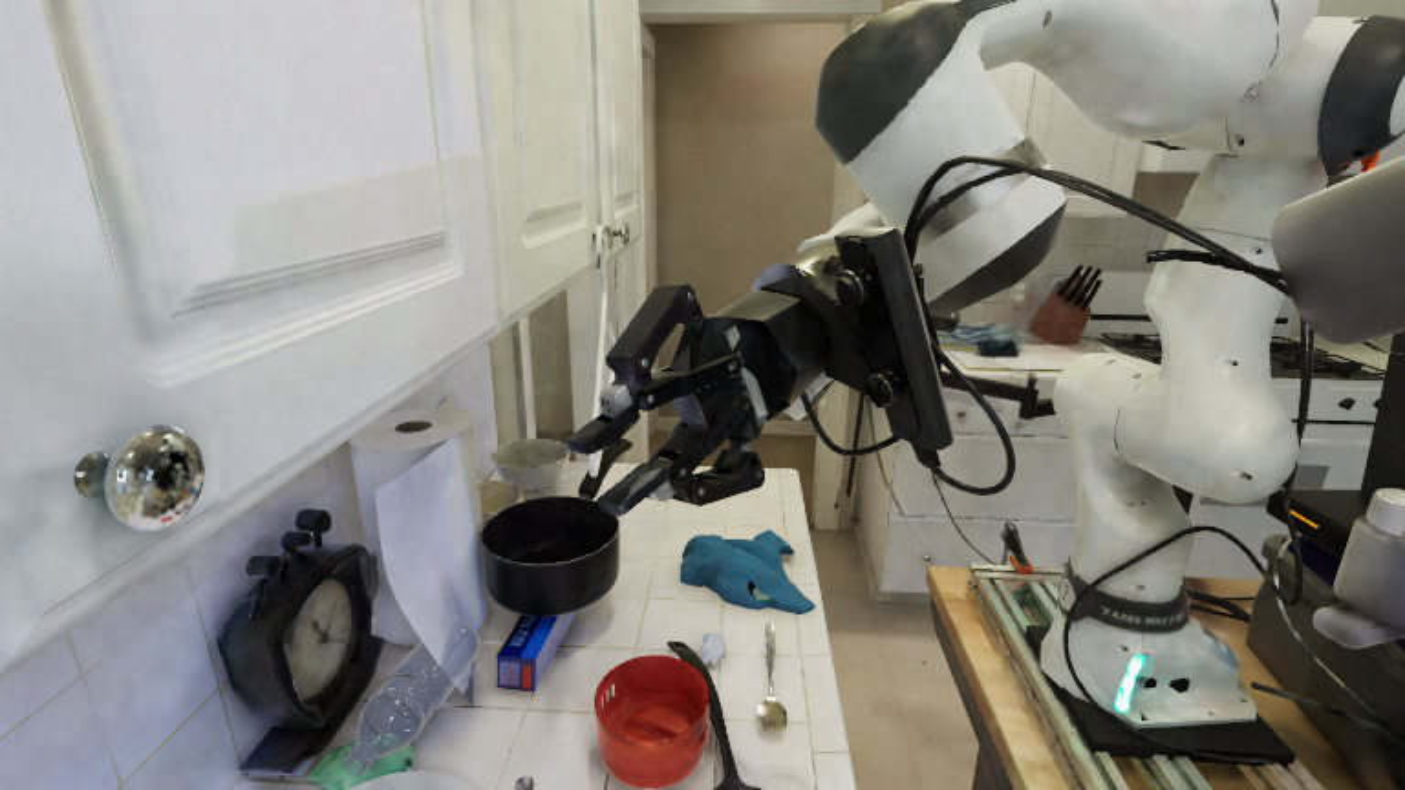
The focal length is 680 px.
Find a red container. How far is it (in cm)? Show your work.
Position in the image: (650, 736)
Edges: (595, 722), (707, 722)
Size in the image = 707 - 595 = 112 px
Real size ≈ 11.5 cm
Depth = focal length * real size / size in the image = 680 * 11.5 / 112 = 69.8 cm
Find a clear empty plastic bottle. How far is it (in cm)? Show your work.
Position in the image: (405, 692)
Edges: (386, 680), (429, 716)
Size in the image = sqrt((429 - 386)^2 + (716 - 680)^2) = 56 px
Real size ≈ 6.2 cm
Depth = focal length * real size / size in the image = 680 * 6.2 / 56 = 75.3 cm
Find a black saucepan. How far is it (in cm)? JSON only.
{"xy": [555, 576], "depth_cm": 84.4}
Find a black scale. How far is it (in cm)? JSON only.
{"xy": [293, 633], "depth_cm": 67.9}
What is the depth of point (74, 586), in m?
0.191
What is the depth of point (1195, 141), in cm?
62.6
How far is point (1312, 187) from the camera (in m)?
0.620
